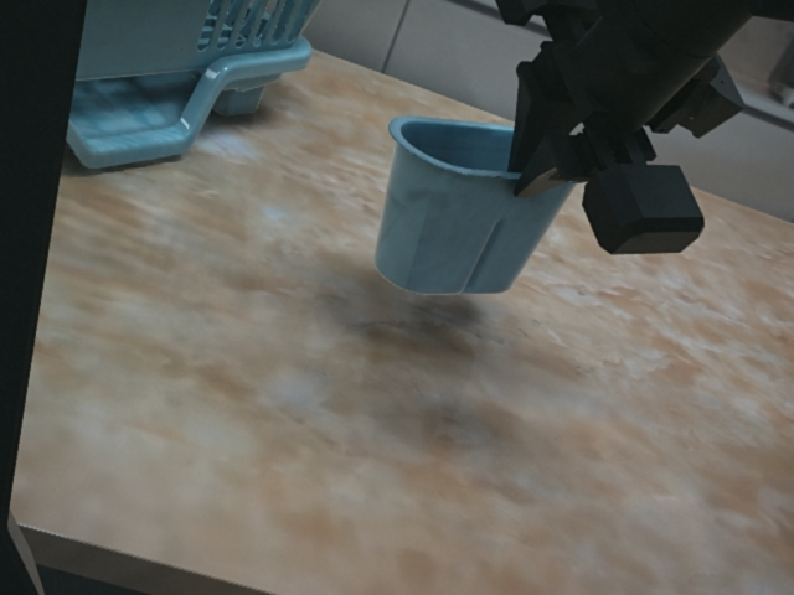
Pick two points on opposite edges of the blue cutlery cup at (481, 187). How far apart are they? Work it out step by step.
Physical span ≈ 11.2 cm
Edge pixels: (470, 293), (489, 124)
Span in pixels = √((489 − 470)² + (293 − 124)²) = 170 px
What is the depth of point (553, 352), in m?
0.763
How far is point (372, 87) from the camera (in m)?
1.057
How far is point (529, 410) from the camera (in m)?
0.690
